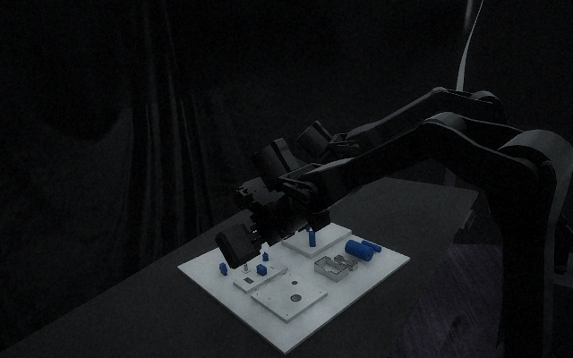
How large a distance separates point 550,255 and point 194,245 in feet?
2.721

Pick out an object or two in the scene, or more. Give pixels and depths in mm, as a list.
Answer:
- thick blue cylinder (352, 245): 887 mm

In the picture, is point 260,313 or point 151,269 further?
point 151,269

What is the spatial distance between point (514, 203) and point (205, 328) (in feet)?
1.919

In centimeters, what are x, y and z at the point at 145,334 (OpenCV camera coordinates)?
(-26.3, 29.0, 72.3)

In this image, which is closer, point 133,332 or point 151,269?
point 133,332

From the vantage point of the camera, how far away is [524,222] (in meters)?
0.336

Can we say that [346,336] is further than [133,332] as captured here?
No

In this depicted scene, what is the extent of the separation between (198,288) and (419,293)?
1.518 feet

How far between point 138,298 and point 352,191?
0.581m

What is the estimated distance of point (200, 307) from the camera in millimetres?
783

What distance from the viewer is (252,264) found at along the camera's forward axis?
0.900m

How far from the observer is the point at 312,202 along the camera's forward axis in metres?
0.510

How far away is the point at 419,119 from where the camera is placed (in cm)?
77.0

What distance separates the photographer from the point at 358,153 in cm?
80.7

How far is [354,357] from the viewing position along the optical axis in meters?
0.632

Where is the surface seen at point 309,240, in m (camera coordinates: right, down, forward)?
(0.055, 0.146, 0.924)

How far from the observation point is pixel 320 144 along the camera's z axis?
2.748 ft
